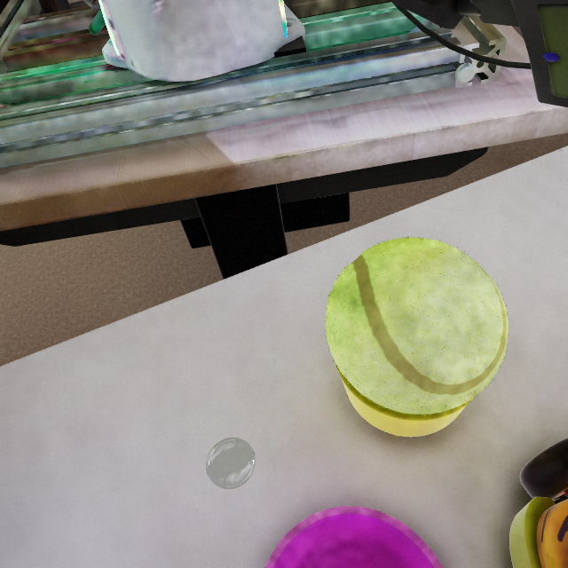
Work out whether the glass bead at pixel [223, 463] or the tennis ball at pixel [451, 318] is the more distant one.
The glass bead, it's more distant.

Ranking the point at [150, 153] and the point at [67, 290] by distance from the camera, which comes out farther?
Farther: the point at [67, 290]

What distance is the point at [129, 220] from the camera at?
0.464 m or so.

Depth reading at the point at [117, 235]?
1.624 m, roughly.

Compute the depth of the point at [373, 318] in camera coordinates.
I'd estimate 0.149 m.

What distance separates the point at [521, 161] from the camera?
Maybe 1.604 m.

